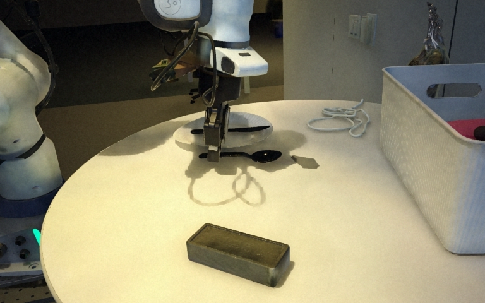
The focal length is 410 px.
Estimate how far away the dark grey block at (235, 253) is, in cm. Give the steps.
Actual size ≈ 13.1 cm
Endpoints: (187, 240), (287, 267)
Size in the image = sqrt((287 - 187)^2 + (267 - 240)^2) = 104 px
Depth = focal length * actual size / size in the image = 410 * 13.1 / 104 = 51.6 cm
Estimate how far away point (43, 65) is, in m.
0.77
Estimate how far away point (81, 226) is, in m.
0.62
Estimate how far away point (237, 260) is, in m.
0.49
